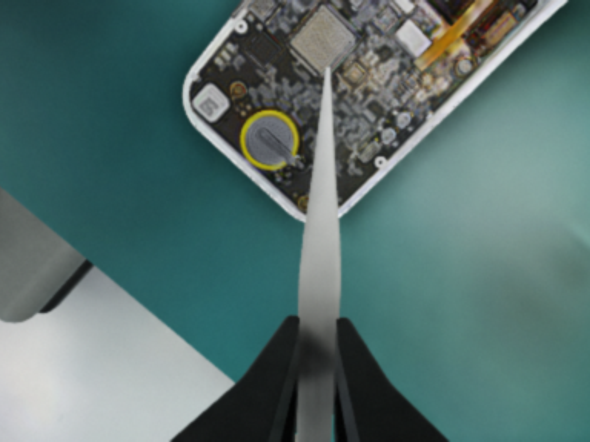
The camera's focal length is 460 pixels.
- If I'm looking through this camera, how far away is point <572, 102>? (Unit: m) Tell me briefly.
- It's about 0.161 m away.
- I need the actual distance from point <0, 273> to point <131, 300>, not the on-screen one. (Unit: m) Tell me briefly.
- Around 0.261 m, point to point.
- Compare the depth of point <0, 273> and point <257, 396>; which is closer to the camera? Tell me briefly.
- Point <257, 396> is closer to the camera.
